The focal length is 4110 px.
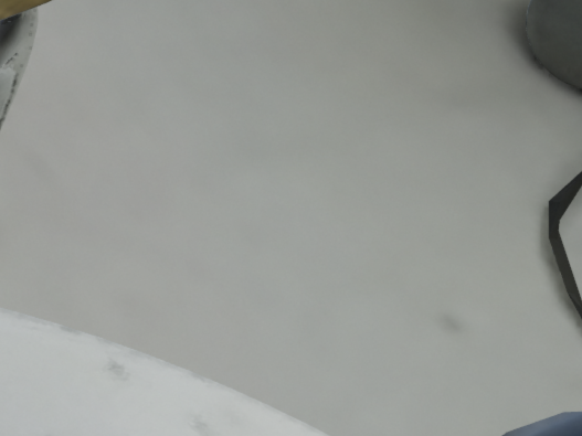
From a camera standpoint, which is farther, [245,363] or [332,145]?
[332,145]

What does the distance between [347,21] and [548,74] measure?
11.4cm

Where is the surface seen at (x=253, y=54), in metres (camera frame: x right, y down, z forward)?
(-0.018, -0.081, 2.024)

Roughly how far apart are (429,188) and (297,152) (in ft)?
0.228

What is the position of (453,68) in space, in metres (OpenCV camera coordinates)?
(0.082, -0.076, 2.087)

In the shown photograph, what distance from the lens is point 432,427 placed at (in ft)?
6.076

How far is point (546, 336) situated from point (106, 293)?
0.231m

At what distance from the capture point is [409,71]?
6.787 ft

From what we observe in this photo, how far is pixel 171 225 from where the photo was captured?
1.890 meters

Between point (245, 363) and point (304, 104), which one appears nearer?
point (245, 363)

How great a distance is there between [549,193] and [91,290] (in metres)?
0.302

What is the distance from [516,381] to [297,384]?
0.400 ft

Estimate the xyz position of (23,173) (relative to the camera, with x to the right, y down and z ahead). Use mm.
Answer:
(-122, -20, 1875)

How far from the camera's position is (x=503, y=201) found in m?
2.013

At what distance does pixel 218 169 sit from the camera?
193.8 centimetres

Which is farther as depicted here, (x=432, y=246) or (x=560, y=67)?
(x=560, y=67)

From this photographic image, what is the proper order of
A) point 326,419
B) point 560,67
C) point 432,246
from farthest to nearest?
point 560,67 > point 432,246 > point 326,419

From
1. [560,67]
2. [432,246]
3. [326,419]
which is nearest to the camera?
[326,419]

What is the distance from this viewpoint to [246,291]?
187.4cm

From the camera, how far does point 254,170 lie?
194.9cm

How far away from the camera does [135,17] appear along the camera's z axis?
200.8 cm

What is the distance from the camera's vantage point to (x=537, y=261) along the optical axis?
6.515 ft

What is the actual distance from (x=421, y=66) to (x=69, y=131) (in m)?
0.238
